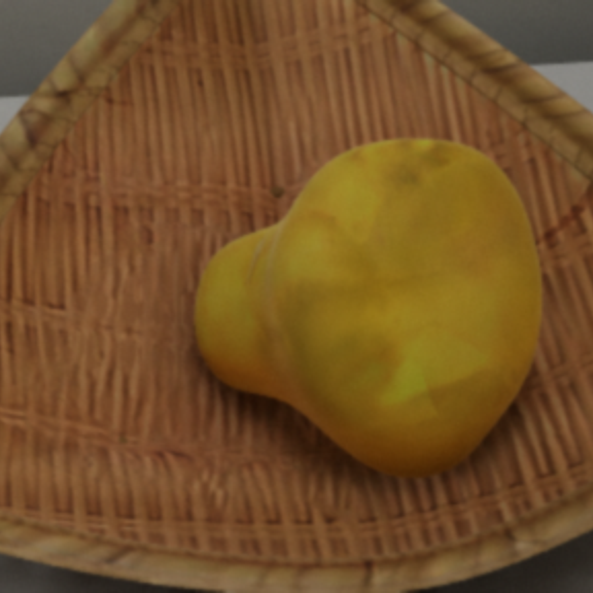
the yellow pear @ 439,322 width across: 6cm.
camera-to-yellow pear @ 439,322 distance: 50cm.
